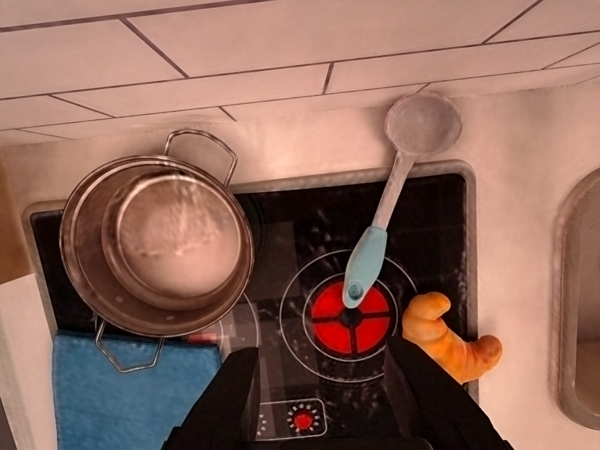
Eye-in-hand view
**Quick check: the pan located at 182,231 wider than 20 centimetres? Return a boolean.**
False

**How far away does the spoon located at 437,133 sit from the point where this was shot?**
Depth: 16.5 centimetres.

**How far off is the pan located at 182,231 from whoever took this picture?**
The pan located at 182,231 sits about 17.5 centimetres away.

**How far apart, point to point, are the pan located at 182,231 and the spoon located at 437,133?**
Around 16.2 centimetres, point to point.

